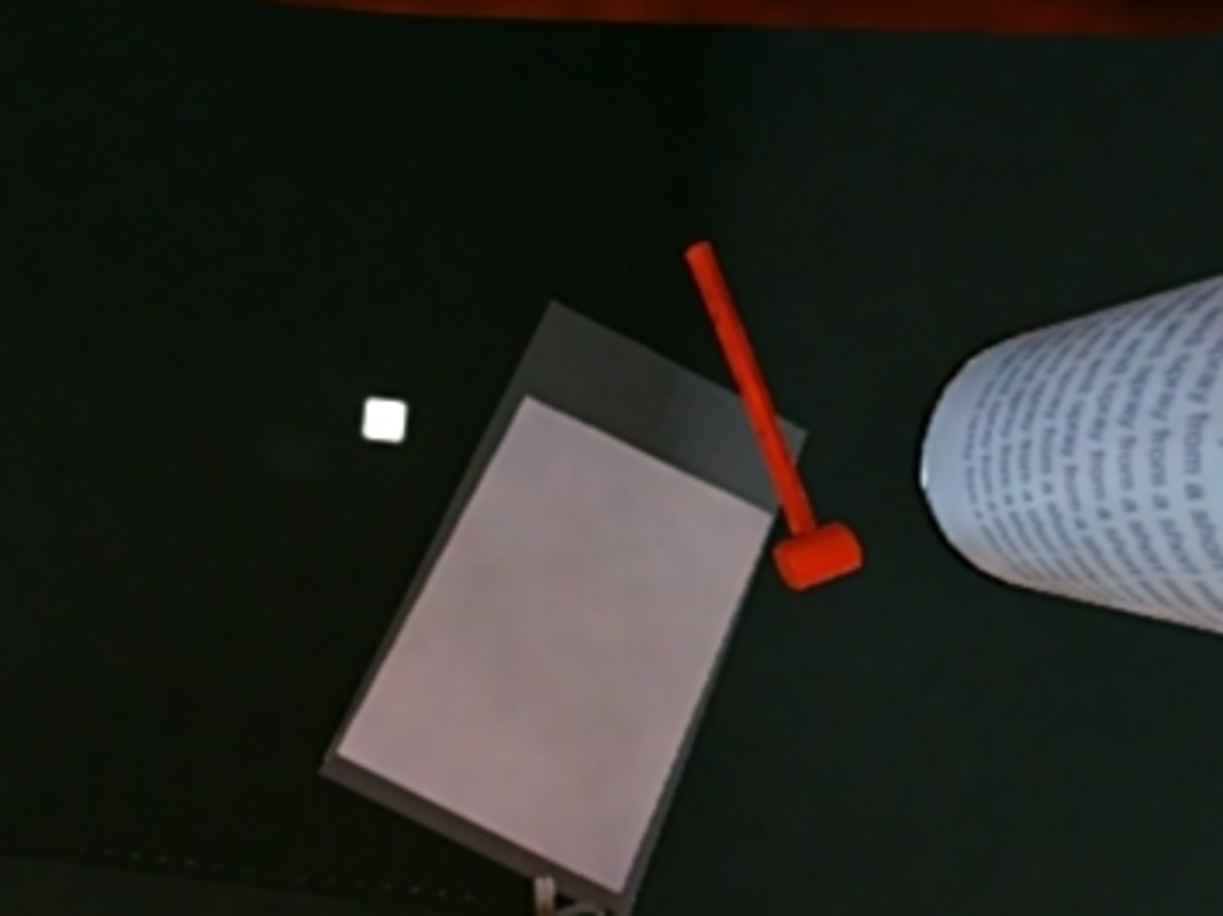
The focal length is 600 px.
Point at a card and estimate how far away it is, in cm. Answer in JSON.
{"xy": [606, 489], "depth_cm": 11.6}
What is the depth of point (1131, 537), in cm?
7.7
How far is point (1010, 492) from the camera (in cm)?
9.5
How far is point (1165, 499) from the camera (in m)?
0.071
